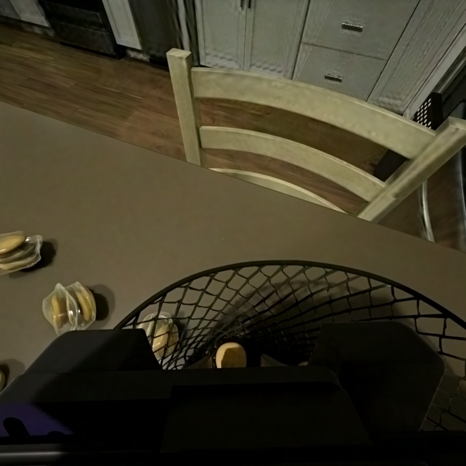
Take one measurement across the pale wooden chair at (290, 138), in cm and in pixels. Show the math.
Physical size ≈ 43.9 cm
Edges: (177, 111), (432, 174)
Size in pixels = √((432 − 177)² + (174 − 111)²) = 263 px
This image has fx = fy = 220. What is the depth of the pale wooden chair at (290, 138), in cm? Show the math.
Distance = focal length × physical size / size in pixels = 220 × 43.9 / 263 = 36.7 cm
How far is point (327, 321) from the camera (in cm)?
19.9
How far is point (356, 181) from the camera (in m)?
0.423
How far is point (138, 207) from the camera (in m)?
0.257
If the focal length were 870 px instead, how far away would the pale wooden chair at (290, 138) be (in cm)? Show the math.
Distance = focal length × physical size / size in pixels = 870 × 43.9 / 263 = 145.2 cm
